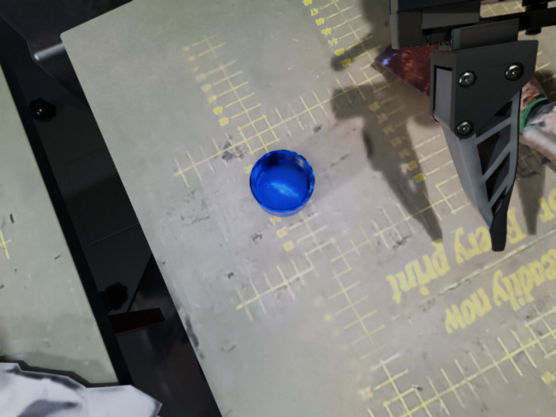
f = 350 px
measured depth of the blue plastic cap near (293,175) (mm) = 241
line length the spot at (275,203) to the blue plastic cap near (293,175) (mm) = 23
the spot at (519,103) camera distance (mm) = 130
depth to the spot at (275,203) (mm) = 237
